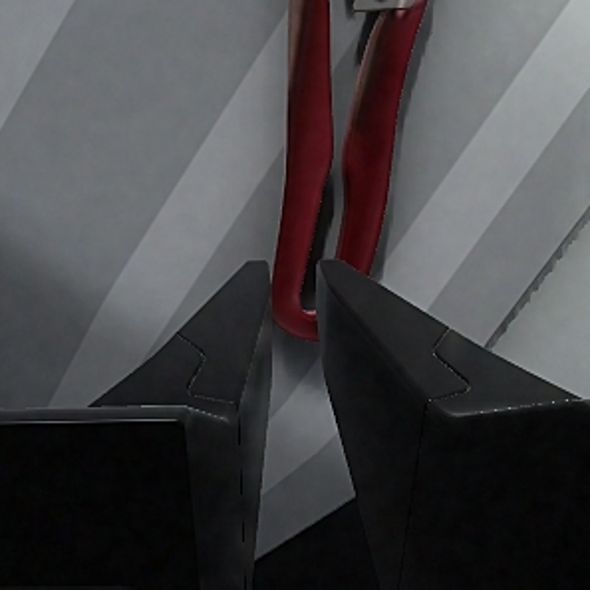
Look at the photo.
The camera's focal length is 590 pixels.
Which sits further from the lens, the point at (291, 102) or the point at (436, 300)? The point at (436, 300)
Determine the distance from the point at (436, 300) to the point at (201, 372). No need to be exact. 10 centimetres
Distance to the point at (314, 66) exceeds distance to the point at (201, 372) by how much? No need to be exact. 7 centimetres
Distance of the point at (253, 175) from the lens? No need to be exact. 14 centimetres
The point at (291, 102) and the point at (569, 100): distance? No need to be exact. 7 centimetres
